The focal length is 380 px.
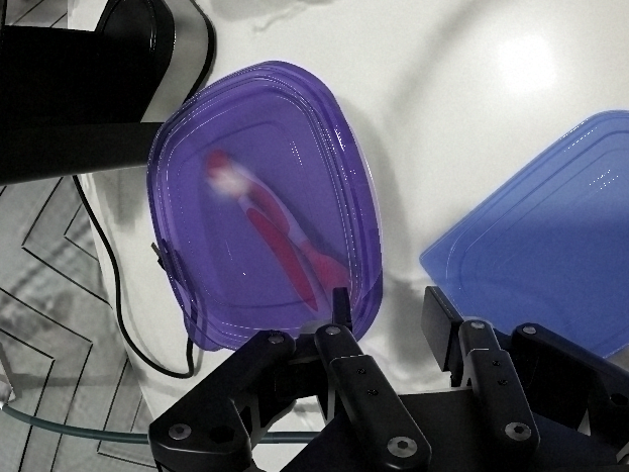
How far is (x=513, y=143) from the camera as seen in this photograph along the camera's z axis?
0.178 meters

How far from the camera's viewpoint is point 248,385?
0.094 meters

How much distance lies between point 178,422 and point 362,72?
0.208 meters

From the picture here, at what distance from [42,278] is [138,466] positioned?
311 millimetres

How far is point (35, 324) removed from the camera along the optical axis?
38.2 centimetres

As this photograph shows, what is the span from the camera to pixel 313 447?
0.244ft

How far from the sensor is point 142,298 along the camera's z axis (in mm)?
418

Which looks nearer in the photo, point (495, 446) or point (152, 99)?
point (495, 446)

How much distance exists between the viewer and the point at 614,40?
5.23 inches

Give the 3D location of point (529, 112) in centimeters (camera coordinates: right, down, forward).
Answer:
(11.3, -6.4, 17.0)

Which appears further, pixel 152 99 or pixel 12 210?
pixel 12 210

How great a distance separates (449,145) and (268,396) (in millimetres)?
160

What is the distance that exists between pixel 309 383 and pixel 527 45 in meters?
0.191

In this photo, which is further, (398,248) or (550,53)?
(398,248)

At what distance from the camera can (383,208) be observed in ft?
0.752

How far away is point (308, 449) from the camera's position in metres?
0.074

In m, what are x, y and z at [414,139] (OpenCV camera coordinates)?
(0.058, -0.055, 0.209)
